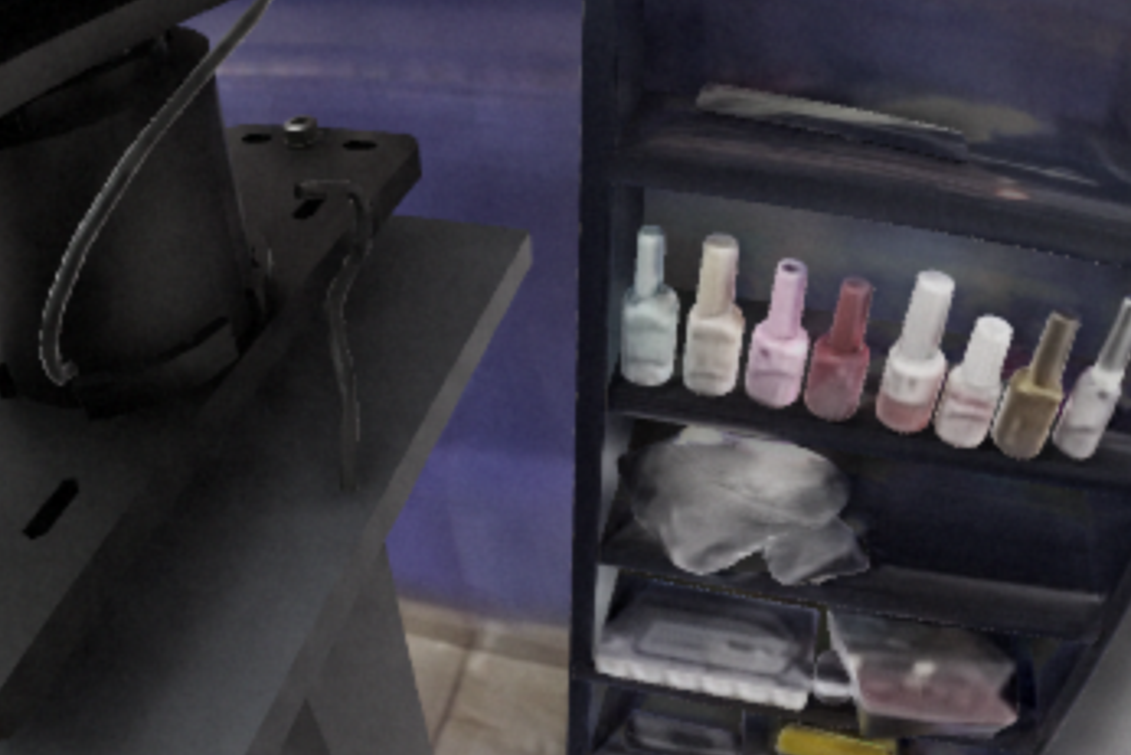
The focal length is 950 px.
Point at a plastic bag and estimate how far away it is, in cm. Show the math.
Location: (684, 485)
Edges: (627, 491), (839, 517)
Size in pixels = sqrt((839 - 627)**2 + (517 - 491)**2) = 214 px
Real size ~ 11.7 cm
Distance = focal length * real size / size in pixels = 950 * 11.7 / 214 = 51.9 cm
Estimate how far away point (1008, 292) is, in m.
0.463
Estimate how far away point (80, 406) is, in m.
0.176
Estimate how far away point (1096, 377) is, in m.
0.388
